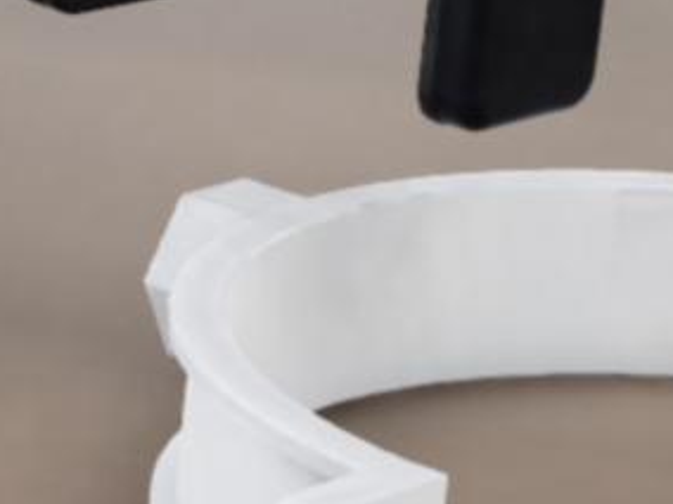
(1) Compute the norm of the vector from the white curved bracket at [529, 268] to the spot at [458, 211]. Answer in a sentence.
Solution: The 3D distance between the white curved bracket at [529, 268] and the spot at [458, 211] comes to 1.2cm.
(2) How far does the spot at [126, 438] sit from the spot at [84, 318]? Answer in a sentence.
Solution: A straight line from the spot at [84, 318] to the spot at [126, 438] would be 3.7cm long.
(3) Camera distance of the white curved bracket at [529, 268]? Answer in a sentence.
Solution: In camera coordinates, the white curved bracket at [529, 268] has a depth of 52.4cm.
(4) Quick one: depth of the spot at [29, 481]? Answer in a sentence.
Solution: The camera depth at the spot at [29, 481] is 48.4cm.
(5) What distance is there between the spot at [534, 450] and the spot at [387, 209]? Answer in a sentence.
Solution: The Euclidean distance from the spot at [534, 450] to the spot at [387, 209] measures 2.8cm.
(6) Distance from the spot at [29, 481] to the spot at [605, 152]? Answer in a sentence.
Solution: distance from the spot at [605, 152] to the spot at [29, 481] is roughly 15.1cm
